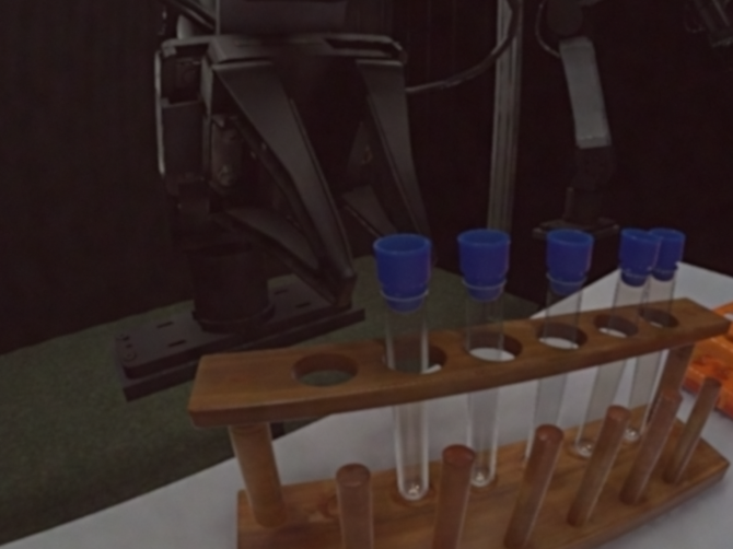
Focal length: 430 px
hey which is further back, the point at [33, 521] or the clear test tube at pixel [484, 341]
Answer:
the point at [33, 521]
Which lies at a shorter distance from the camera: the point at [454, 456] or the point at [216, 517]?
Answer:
the point at [454, 456]
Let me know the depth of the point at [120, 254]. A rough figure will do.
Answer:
about 1.64 m
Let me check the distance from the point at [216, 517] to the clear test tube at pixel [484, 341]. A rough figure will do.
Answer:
about 0.14 m
